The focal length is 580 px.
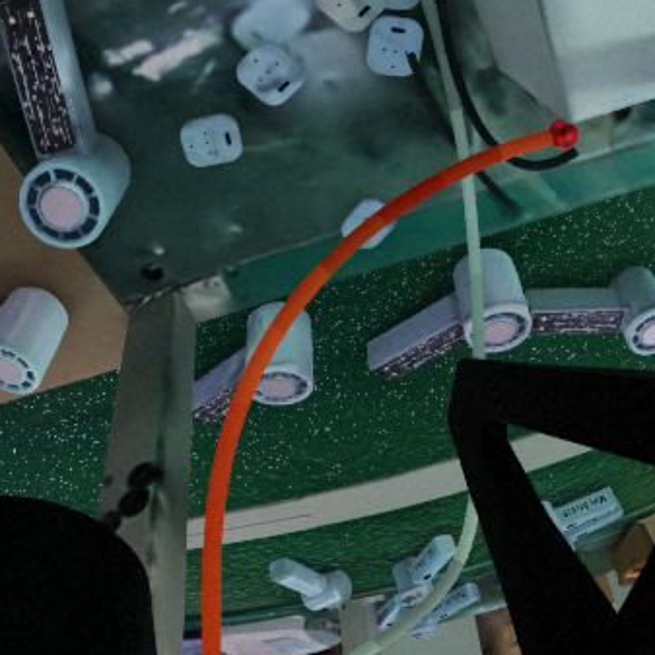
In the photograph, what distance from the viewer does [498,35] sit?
0.960 feet

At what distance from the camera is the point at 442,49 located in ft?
1.01

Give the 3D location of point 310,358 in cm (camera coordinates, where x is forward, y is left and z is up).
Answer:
(43.4, 1.3, -2.3)

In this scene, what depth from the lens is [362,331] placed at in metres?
0.50

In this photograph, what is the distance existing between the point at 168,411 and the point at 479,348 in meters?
0.19

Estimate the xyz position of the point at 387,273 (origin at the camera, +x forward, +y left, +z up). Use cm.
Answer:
(45.9, -4.9, 4.3)

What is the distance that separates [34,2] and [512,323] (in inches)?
14.66

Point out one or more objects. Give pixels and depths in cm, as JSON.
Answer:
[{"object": "pale hose", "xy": [453, 568], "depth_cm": 31.1}, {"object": "white fan", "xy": [84, 205], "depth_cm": 28.0}, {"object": "end plate", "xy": [341, 4], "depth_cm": 28.7}]

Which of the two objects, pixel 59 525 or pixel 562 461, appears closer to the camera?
pixel 59 525

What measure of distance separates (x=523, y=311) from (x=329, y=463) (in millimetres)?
307

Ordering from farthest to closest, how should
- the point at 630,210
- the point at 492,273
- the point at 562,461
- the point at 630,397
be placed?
the point at 562,461, the point at 630,210, the point at 492,273, the point at 630,397

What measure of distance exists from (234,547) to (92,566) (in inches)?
31.37

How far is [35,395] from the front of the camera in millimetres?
502

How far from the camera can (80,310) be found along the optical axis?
410mm

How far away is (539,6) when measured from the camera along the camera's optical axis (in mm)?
222

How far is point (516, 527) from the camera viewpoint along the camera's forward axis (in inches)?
3.52

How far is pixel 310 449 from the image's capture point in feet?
1.99
